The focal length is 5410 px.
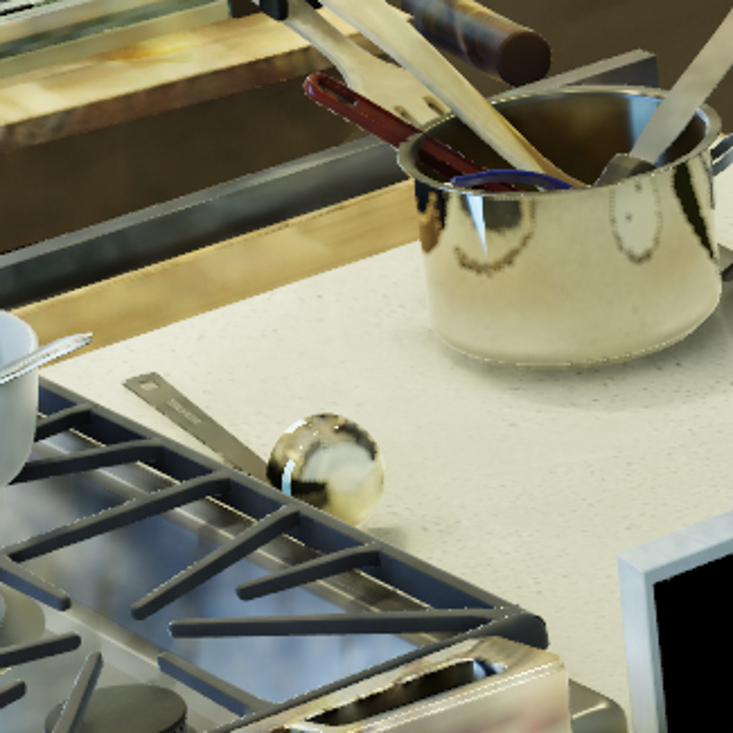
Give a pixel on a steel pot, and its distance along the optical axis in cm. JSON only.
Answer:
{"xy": [483, 301], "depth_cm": 281.8}

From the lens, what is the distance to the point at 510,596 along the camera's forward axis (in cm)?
257.3

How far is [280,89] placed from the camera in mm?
3472

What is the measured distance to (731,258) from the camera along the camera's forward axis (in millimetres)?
2946

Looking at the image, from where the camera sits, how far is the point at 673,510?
8.681 feet

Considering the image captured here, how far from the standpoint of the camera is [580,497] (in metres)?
2.674

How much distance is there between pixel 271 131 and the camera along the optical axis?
11.411 ft

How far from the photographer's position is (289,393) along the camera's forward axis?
2.843 m

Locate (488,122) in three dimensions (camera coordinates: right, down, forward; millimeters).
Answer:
(65, -130, 2899)

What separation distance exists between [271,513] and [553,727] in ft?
0.947

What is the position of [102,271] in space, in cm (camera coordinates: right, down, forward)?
(-15.8, -5.7, 323.6)

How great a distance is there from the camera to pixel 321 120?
349.5 cm
